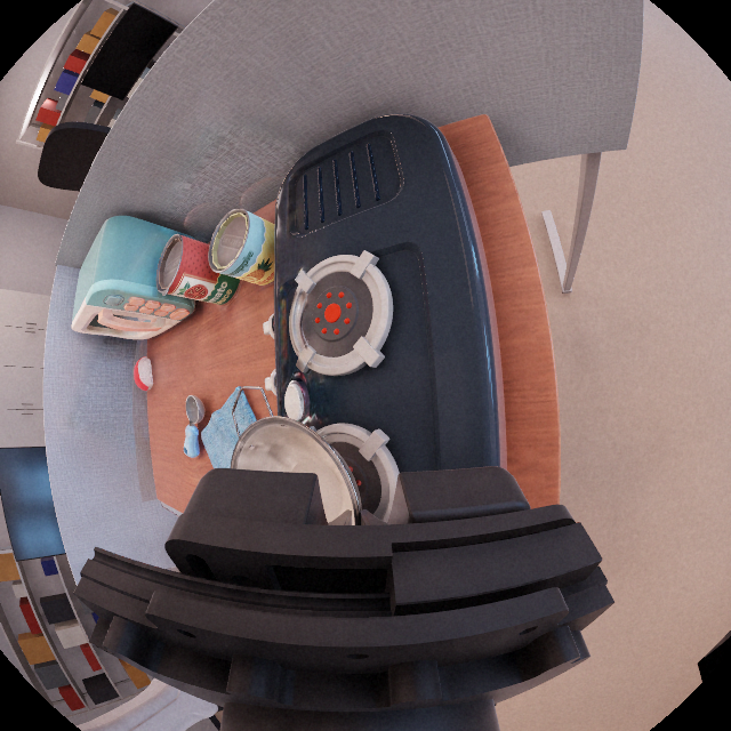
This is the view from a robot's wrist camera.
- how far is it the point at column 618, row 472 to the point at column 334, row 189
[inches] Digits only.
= 37.3
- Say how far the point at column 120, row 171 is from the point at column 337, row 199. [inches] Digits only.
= 9.5
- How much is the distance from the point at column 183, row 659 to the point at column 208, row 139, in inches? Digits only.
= 13.1
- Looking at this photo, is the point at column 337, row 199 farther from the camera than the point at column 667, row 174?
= No
